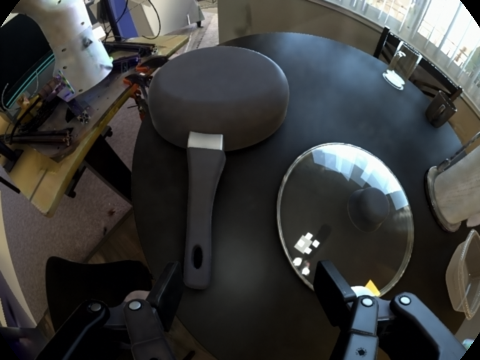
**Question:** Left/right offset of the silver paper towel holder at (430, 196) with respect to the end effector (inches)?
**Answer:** Right 15.8 in

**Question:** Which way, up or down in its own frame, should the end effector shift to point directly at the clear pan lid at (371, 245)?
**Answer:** Down

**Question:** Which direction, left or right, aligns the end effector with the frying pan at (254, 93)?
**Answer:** Right

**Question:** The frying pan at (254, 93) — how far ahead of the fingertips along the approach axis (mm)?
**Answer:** 167 mm

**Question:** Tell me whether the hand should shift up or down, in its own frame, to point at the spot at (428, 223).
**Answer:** Down

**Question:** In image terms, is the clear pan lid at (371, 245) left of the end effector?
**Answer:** Nope

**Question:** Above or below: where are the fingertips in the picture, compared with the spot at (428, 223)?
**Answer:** Below

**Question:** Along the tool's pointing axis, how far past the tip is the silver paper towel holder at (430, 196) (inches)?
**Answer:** 6.4 in

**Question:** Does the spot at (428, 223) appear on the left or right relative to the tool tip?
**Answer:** Right

